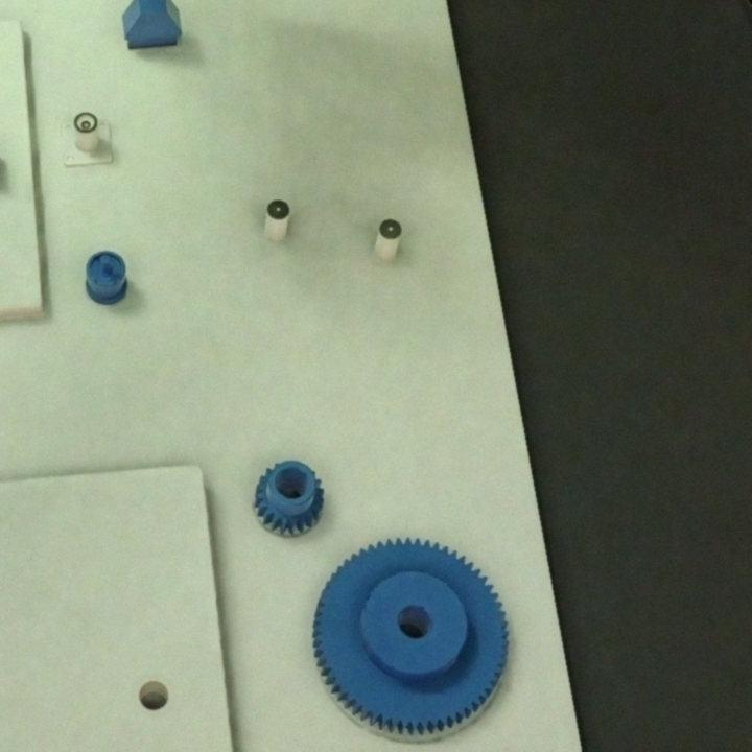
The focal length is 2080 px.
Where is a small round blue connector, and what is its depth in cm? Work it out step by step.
Pixel: (110, 273)
Edges: (106, 250), (106, 304)
Apparent size = 304 - 250 = 54 px
True size ≈ 2.0 cm
Depth = focal length × true size / apparent size = 2080 × 2.0 / 54 = 77.0 cm
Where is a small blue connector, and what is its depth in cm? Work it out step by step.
Pixel: (144, 23)
Edges: (122, 22), (179, 17)
Apparent size = √((179 - 122)² + (22 - 17)²) = 57 px
True size ≈ 2.1 cm
Depth = focal length × true size / apparent size = 2080 × 2.1 / 57 = 76.6 cm
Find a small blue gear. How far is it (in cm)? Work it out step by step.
Pixel: (267, 498)
Edges: (256, 498), (322, 498)
Apparent size = 322 - 256 = 66 px
True size ≈ 2.2 cm
Depth = focal length × true size / apparent size = 2080 × 2.2 / 66 = 69.3 cm
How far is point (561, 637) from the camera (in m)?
0.687
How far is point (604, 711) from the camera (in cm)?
67.6
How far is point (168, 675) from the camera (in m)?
0.655
